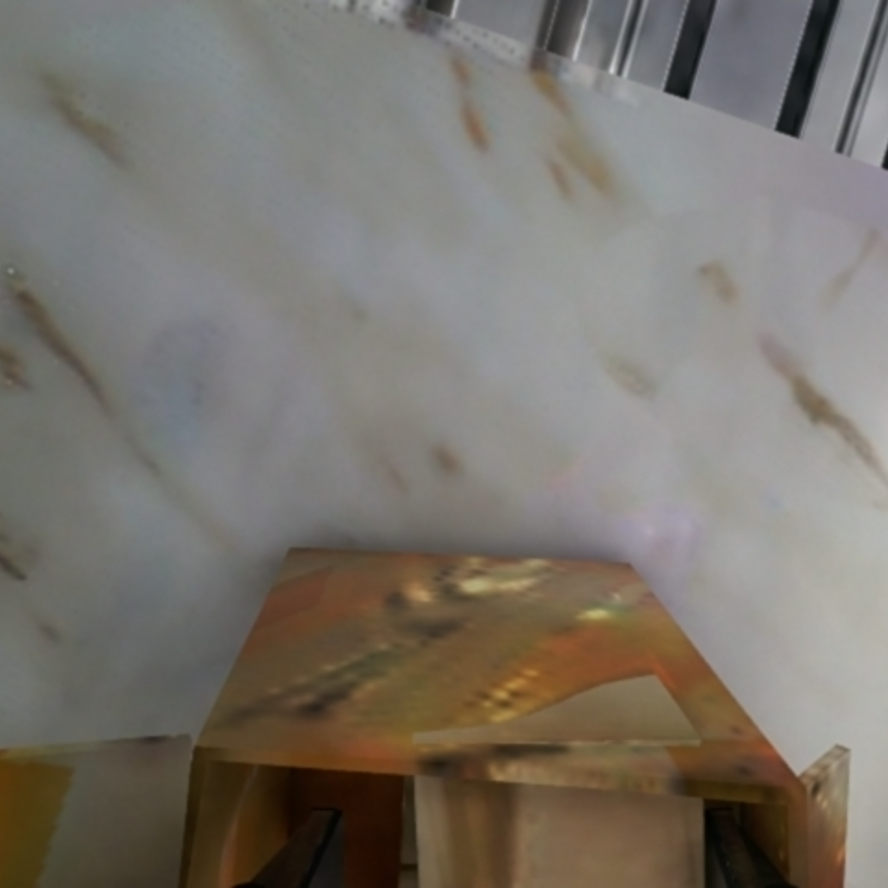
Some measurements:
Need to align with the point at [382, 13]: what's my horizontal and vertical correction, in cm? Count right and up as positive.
-4.6, 20.9
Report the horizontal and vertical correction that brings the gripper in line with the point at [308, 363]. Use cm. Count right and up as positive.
-7.1, 10.3
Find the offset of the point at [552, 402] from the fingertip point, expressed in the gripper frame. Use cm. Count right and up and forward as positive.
0.6, 9.0, 10.0
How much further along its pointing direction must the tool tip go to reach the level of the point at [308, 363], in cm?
8.8
